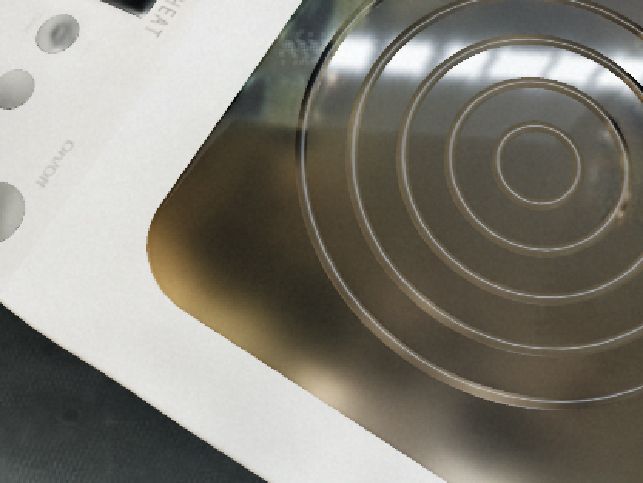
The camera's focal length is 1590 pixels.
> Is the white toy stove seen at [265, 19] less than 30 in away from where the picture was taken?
Yes.
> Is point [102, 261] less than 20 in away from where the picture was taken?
Yes.
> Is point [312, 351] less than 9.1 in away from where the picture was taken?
No.
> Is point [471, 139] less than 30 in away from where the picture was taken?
Yes.
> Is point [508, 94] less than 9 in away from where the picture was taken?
No.
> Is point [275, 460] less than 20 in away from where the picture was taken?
Yes.
